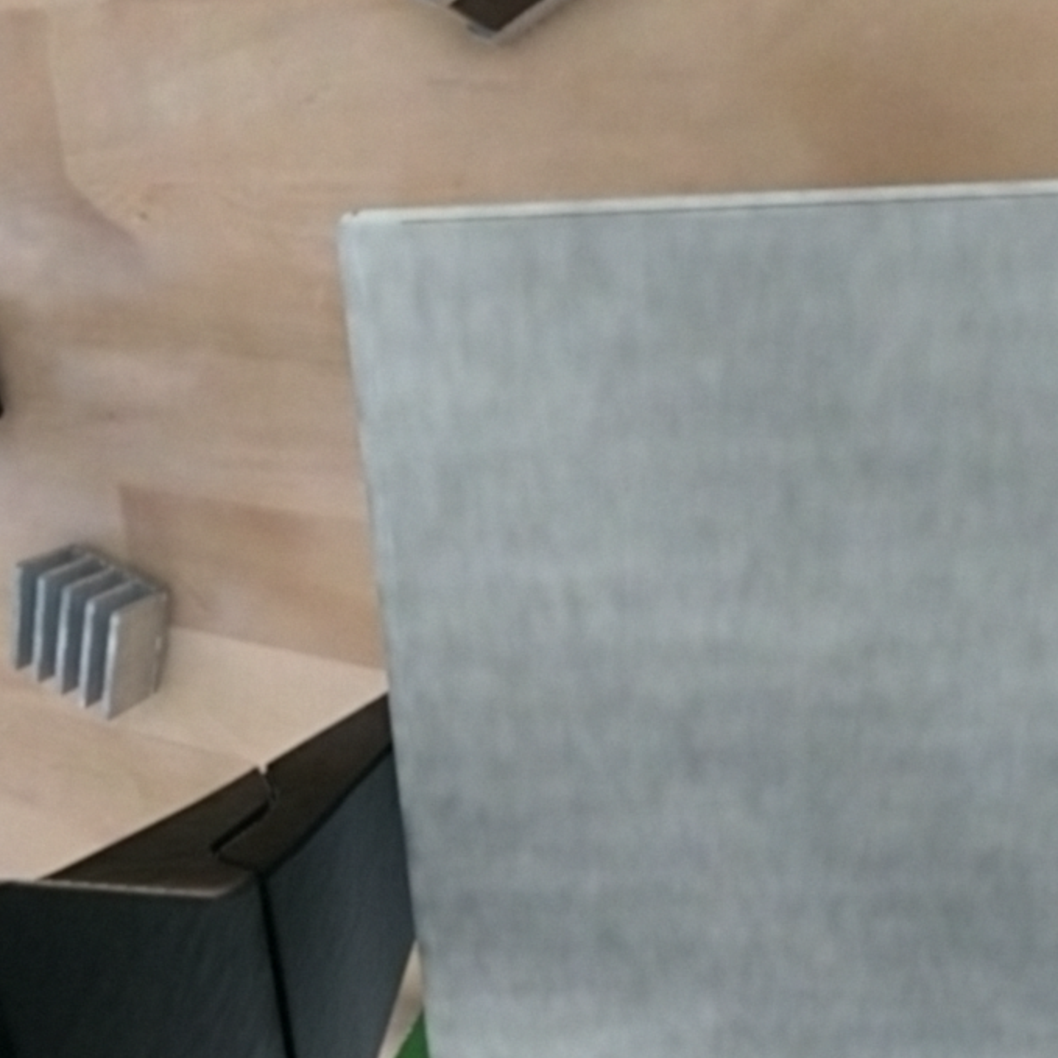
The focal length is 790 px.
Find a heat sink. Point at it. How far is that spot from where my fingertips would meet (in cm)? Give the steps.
Where the fingertips would meet: pixel (711, 699), depth ≈ 10.7 cm
Heat sink: pixel (122, 631), depth ≈ 24.7 cm
Forward = object depth − fingertip depth = 24.7 − 10.7 = 14.0 cm
Right of the fingertips ≈ -16.1 cm
Down from the fingertips ≈ 1.6 cm
Straight-line distance = √(forward² + right² + down²) = √(14.0² + (-16.1)² + 1.6²) = 21.4 cm
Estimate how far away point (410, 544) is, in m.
0.063
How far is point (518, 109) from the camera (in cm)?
18.9
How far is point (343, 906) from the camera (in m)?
0.069
